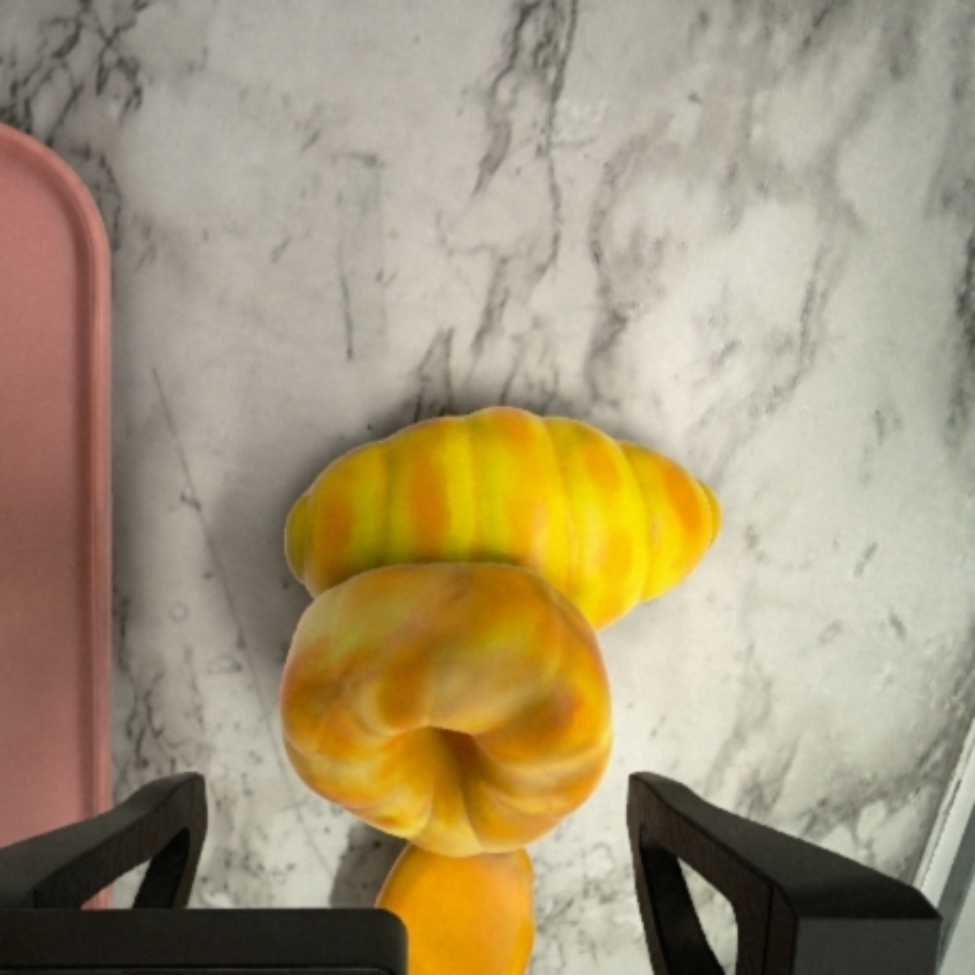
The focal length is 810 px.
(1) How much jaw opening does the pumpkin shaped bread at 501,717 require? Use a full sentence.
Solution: Side to side, the width of the pumpkin shaped bread at 501,717 is about 0.083 meters.
